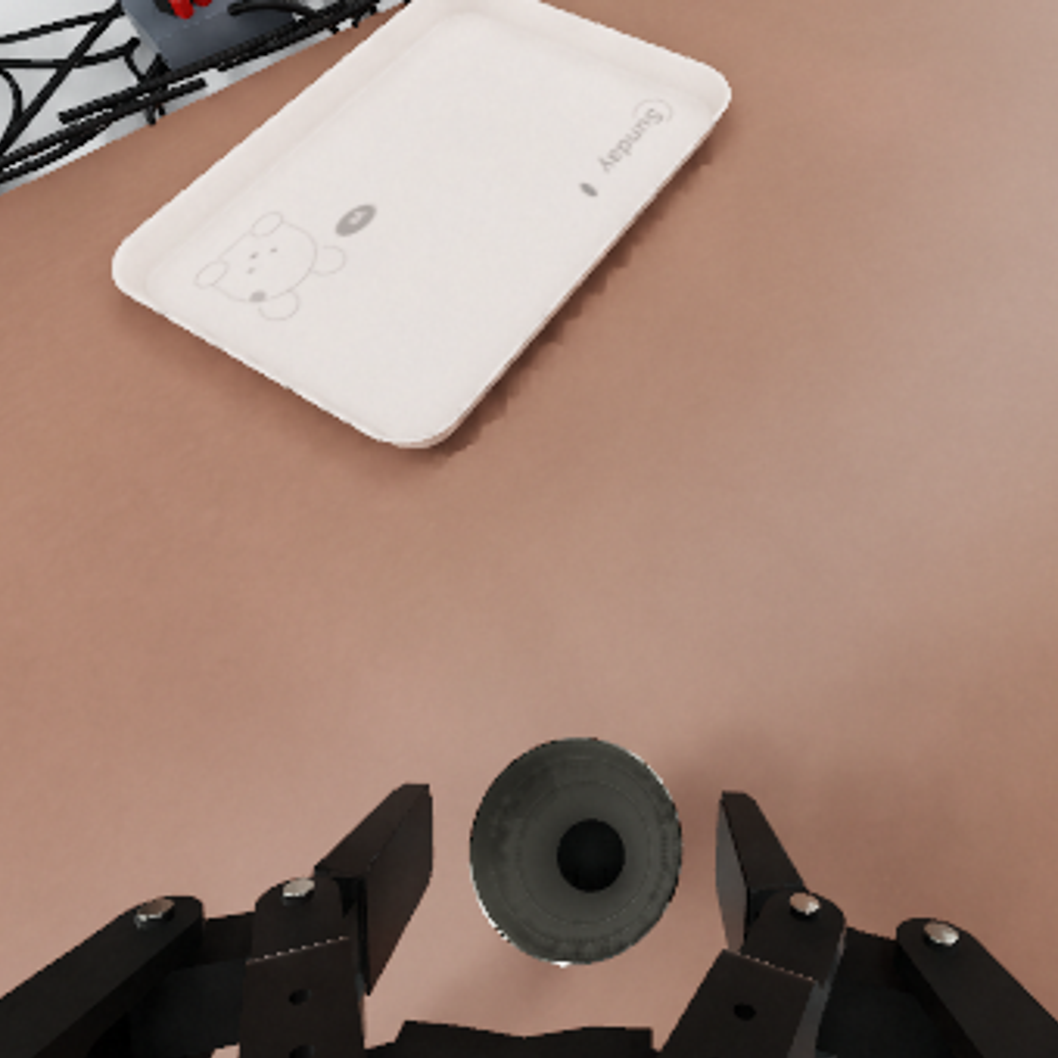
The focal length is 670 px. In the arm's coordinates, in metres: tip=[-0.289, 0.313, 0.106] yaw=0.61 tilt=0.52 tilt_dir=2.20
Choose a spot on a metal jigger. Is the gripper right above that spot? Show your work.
Metal jigger: pixel (571, 875)
Going straight down, the gripper lands at: (587, 829)
Gap right in the picture ≈ -0.004 m
Gap up in the picture ≈ -0.013 m
Picture right, in the arm's axes = (cos(yaw), sin(yaw)) = (cos(0.61), sin(0.61)) = (0.820, 0.573)
Picture up, in the arm's axes = (-sin(yaw), cos(yaw)) = (-0.573, 0.820)
Move = gap right × picture right + gap up × picture up = -0.004 × (0.820, 0.573) + (-0.013) × (-0.573, 0.820) = (0.004, -0.013) m
New position = tip + move = (-0.289, 0.313) + (0.004, -0.013) = (-0.285, 0.300) m
Length of the move = √(0.004² + (-0.013)²) = 0.014 m
Lined up (within 0.02 m)? 0.014 < 0.02, so yes
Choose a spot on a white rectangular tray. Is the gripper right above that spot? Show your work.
White rectangular tray: pixel (524, 135)
Going straight down, the gripper lands at: (587, 829)
Gap right in the picture ≈ -0.060 m
Gap up in the picture ≈ 0.391 m
Picture right, in the arm's axes = (cos(yaw), sin(yaw)) = (cos(0.61), sin(0.61)) = (0.820, 0.573)
Picture up, in the arm's axes = (-sin(yaw), cos(yaw)) = (-0.573, 0.820)
Move = gap right × picture right + gap up × picture up = -0.060 × (0.820, 0.573) + 0.391 × (-0.573, 0.820) = (-0.273, 0.286) m
New position = tip + move = (-0.289, 0.313) + (-0.273, 0.286) = (-0.562, 0.599) m
Length of the move = √((-0.273)² + 0.286²) = 0.395 m
Lined up (within 0.02 m)? 0.395 ≥ 0.02, so no
